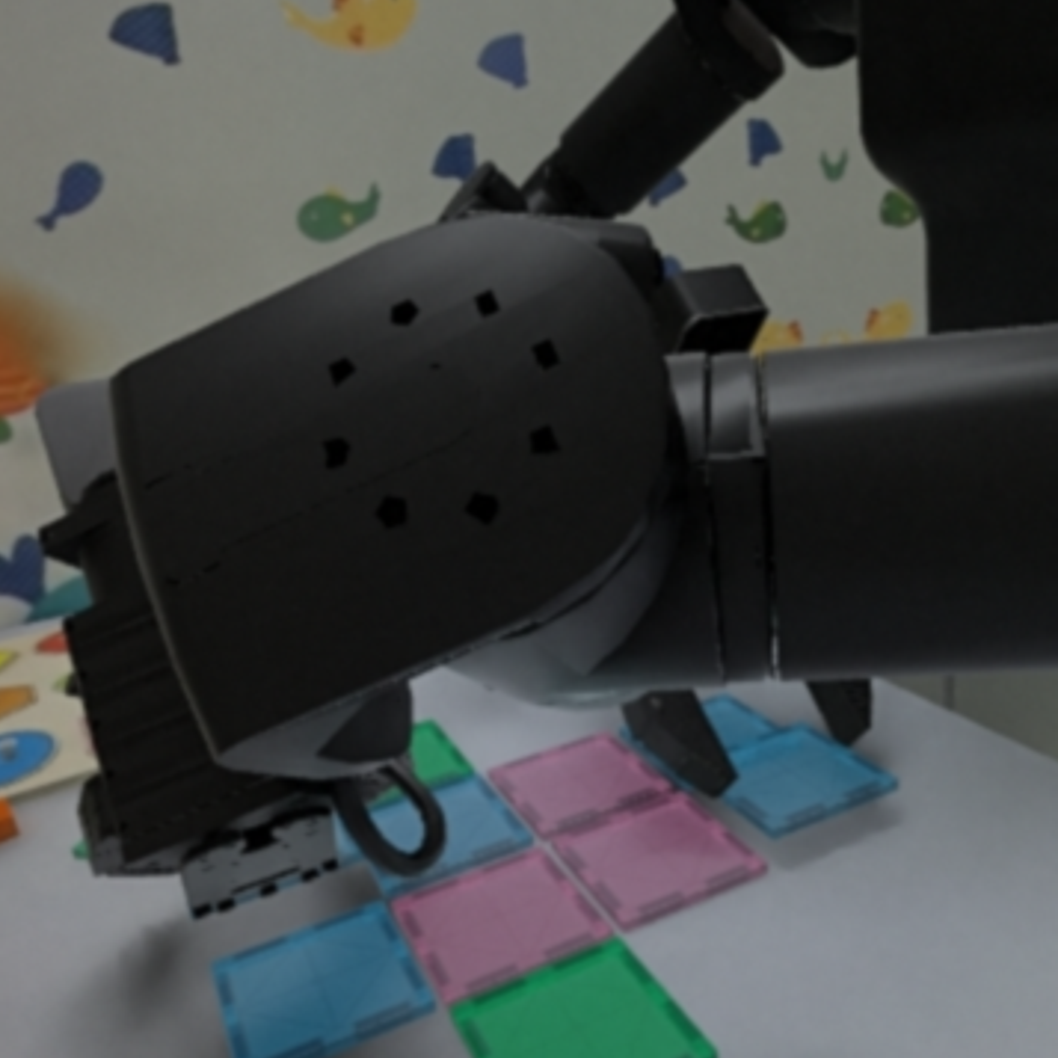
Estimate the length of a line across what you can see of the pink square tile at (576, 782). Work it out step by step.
Actual size ≈ 7.7 cm
Edges: (513, 807), (642, 758)
Size in pixels = sqrt((642 - 513)^2 + (807 - 758)^2) = 138 px
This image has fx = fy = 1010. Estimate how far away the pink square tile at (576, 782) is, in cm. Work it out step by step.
Distance = focal length * actual size / size in pixels = 1010 * 7.7 / 138 = 56.4 cm
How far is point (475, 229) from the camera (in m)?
0.178
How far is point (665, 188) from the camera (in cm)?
104.8
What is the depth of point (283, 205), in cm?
88.2
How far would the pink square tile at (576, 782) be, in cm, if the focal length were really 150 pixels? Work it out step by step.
Distance = focal length * actual size / size in pixels = 150 * 7.7 / 138 = 8.4 cm
